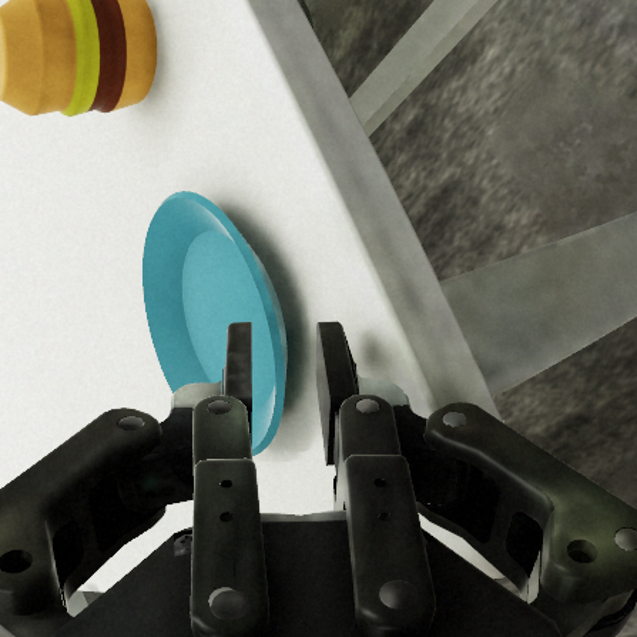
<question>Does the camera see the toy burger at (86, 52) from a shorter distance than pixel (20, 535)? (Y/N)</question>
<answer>N</answer>
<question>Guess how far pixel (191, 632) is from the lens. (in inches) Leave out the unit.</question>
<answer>4</answer>
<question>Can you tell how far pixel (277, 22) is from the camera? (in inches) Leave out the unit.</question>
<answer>8</answer>
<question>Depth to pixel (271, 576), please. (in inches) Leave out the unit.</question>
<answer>5</answer>
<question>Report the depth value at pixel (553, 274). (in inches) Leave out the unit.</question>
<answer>13</answer>
